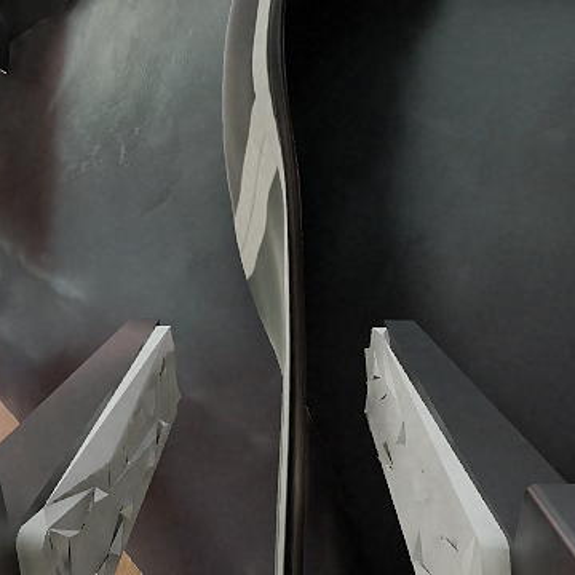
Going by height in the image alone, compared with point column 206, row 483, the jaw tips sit higher.
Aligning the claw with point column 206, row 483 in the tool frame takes 1 inch left and 2 inches down.
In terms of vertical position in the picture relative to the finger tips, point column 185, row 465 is further down.
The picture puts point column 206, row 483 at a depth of 5 inches.
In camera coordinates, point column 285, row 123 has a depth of 3 inches.
